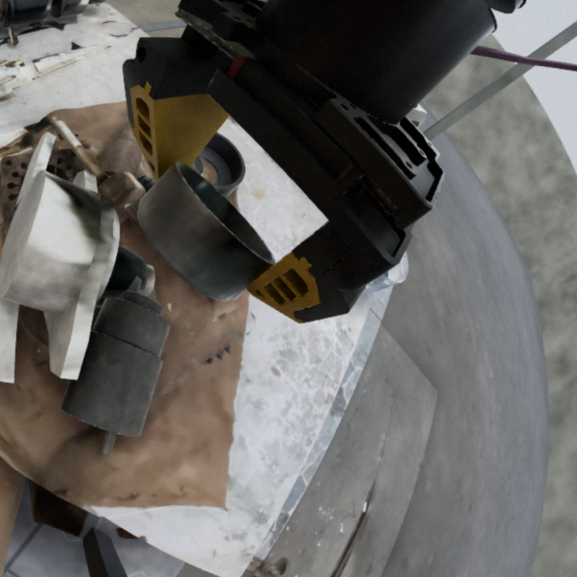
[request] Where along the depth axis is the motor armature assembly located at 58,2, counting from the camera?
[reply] 205mm
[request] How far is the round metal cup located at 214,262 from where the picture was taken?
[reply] 122mm
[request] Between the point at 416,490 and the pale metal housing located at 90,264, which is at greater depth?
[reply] the point at 416,490
